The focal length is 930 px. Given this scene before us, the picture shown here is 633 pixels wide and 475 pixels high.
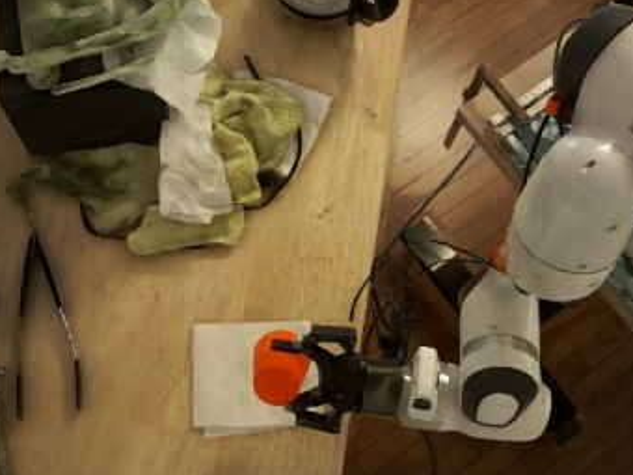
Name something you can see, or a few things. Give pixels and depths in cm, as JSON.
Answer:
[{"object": "orange cup", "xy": [272, 388], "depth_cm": 113.6}, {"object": "yellow green cloth", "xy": [250, 151], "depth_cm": 134.1}, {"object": "crumpled white paper", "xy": [196, 166], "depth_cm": 130.7}]

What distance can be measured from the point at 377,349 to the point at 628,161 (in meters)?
1.48

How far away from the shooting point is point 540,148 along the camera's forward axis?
4.751ft

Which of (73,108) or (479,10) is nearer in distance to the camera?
(73,108)

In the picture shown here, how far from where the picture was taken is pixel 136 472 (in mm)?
1250

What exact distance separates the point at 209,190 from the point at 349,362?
0.33 meters

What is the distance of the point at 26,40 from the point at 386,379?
0.63 metres

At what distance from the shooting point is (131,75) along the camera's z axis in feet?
3.93

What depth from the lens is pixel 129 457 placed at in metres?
1.25

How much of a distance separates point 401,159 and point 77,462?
1.38 meters

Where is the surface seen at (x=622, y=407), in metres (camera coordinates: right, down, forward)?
(0.750, 0.415, 2.264)

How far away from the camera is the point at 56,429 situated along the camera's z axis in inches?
49.60

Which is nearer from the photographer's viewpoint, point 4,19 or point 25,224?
point 4,19

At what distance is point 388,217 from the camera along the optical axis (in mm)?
2362

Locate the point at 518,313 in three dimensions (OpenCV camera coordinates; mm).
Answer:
(241, 91, 1105)

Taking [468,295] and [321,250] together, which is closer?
[468,295]

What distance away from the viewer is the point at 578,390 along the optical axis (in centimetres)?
226.8

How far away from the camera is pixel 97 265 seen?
1.33 m
